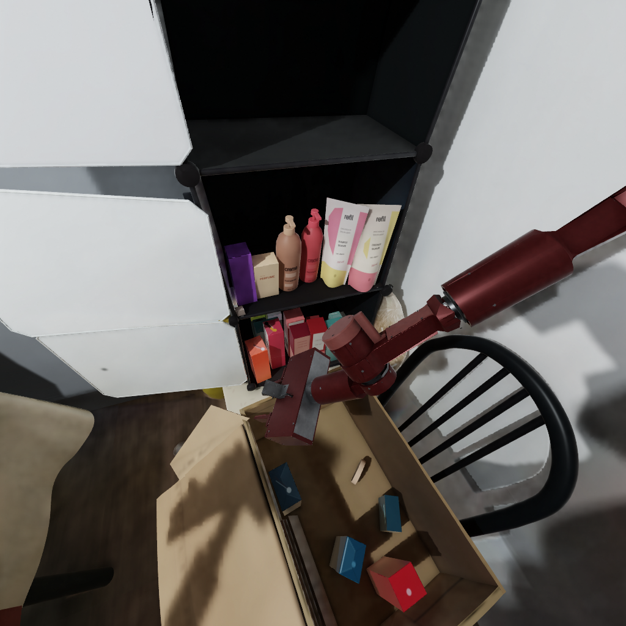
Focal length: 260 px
How much distance separates the camera from the brownish-grey strip at x=320, y=596?
(1) 5 in
(2) 10 in
(3) 41 in
(4) 20 in
(4) 20 in
Say the depth of the point at x=25, y=286.
(1) 19 in
(2) 33 in
(1) 19 in
Please tell me the depth of the black chair at x=556, y=414 as seen from the camera.
(1) 2 in
(2) 9 in
(3) 17 in
(4) 4 in
(3) 17 in
Checking: how far is the red box at x=386, y=573 from my camera right now?
(1) 12 in
(2) 20 in
(3) 55 in
(4) 33 in
(2) 20 in
Need depth of the beige box at x=265, y=283 from the camera.
(1) 42 in
(2) 113 in
(3) 26 in
(4) 69 in
(3) 26 in
i need the depth for the point at x=169, y=556
(1) 24 in
(2) 14 in
(1) 24 in
